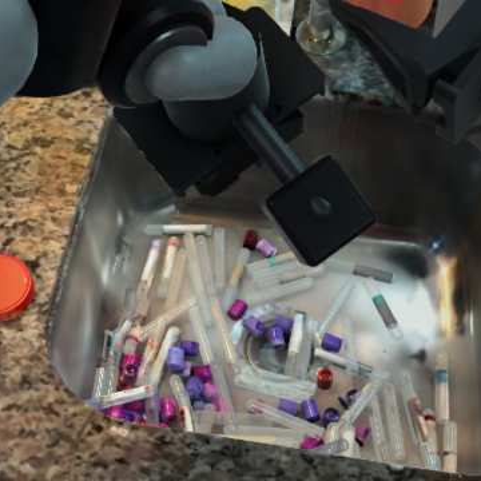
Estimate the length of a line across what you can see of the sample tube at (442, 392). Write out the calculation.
Physical size ≈ 7.5 cm
Endpoints: (442, 350), (442, 423)
Size in the image = 423 - 350 = 73 px
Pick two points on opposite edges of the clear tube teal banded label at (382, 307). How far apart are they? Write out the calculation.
Physical size ≈ 7.8 cm
Endpoints: (366, 278), (400, 340)
Size in the image = sqrt((400 - 366)^2 + (340 - 278)^2) = 71 px
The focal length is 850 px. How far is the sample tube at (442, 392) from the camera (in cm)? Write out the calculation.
Distance = focal length * physical size / size in the image = 850 * 7.5 / 73 = 87.3 cm
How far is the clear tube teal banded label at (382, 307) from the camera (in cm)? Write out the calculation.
Distance = focal length * physical size / size in the image = 850 * 7.8 / 71 = 93.4 cm
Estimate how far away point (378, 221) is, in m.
0.959
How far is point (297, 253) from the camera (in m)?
0.424
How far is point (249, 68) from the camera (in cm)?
39.7
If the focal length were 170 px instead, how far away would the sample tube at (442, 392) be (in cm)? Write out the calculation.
Distance = focal length * physical size / size in the image = 170 * 7.5 / 73 = 17.5 cm
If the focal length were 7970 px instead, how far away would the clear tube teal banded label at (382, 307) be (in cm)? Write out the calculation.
Distance = focal length * physical size / size in the image = 7970 * 7.8 / 71 = 875.6 cm
